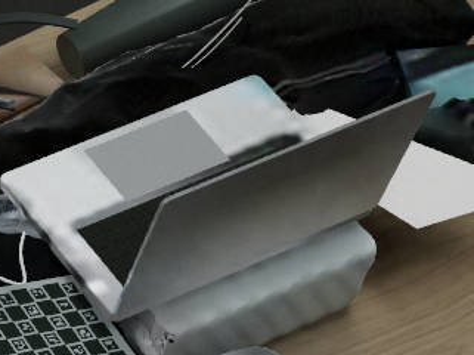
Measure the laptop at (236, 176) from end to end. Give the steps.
Physical size ≈ 43.3 cm
Edges: (51, 251), (435, 97)
Size in pixels = sqrt((435 - 51)^2 + (251 - 97)^2) = 414 px
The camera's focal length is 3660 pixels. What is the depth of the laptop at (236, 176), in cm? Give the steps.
Distance from the camera = focal length * physical size / size in pixels = 3660 * 43.3 / 414 = 382.8 cm
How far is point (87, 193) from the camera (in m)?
3.904
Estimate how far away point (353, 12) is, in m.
4.196
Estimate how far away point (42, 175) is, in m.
3.915
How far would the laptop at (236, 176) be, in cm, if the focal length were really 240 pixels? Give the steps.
Distance from the camera = focal length * physical size / size in pixels = 240 * 43.3 / 414 = 25.1 cm
